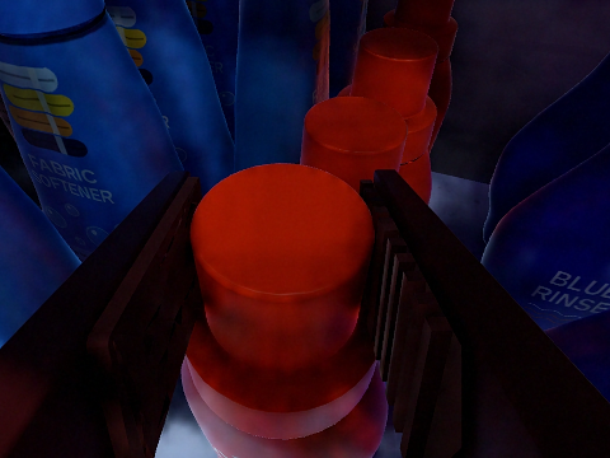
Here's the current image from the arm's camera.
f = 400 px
### What is the true 3D distance from the spot at pixel <318, 90> to the spot at pixel <463, 200>?
[a] 0.195 metres
[b] 0.347 metres
[c] 0.109 metres
[d] 0.618 metres
a

### Find the real distance, not the image one, between the spot at pixel <603, 209> and the spot at pixel <555, 289>.
[a] 0.023 metres
[b] 0.034 metres
[c] 0.049 metres
c

### The spot at pixel <345, 192> is how far from the camera?
[a] 0.066 metres
[b] 0.044 metres
a

### Seen from the camera, which is farther off, the spot at pixel <463, 200> or the spot at pixel <555, 289>?
[a] the spot at pixel <555, 289>
[b] the spot at pixel <463, 200>
b

